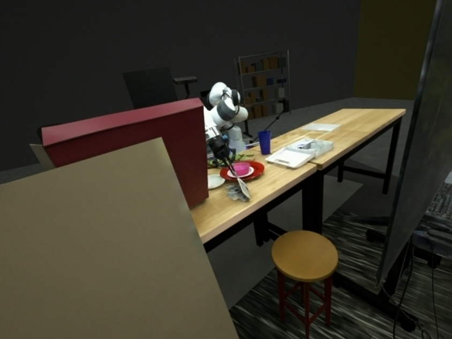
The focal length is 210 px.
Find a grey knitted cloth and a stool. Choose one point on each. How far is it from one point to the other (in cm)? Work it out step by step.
Grey knitted cloth: pixel (239, 191), depth ≈ 102.2 cm
Stool: pixel (307, 259), depth ≈ 102.2 cm
Offset across the image ≈ 46.2 cm
Depth offset = 102.2 − 102.2 = 0.0 cm
Total distance = √(offset across the image² + depth offset²) = √(46.2² + 0.0²) = 46.2 cm
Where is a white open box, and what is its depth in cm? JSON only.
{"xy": [288, 157], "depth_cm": 132.5}
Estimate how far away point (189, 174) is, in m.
0.846
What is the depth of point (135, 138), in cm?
62.8
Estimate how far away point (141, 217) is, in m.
0.592
